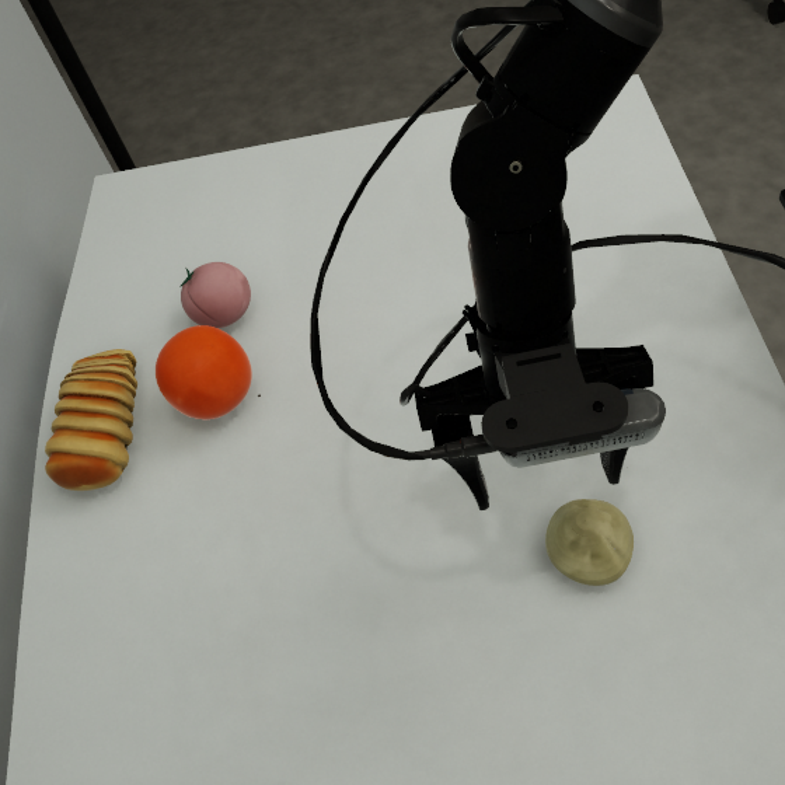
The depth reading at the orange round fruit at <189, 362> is 26.7 in.
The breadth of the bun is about 2.4 in.
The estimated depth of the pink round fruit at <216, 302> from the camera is 29.7 in.
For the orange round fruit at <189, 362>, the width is 3.0 in.
